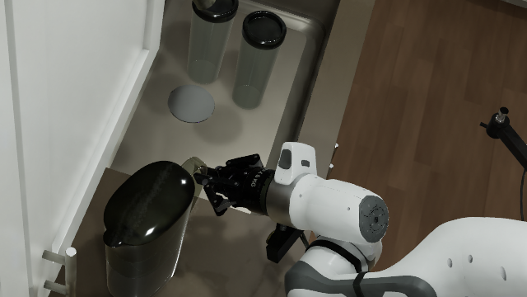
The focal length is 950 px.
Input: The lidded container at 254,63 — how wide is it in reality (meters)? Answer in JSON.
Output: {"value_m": 0.08}
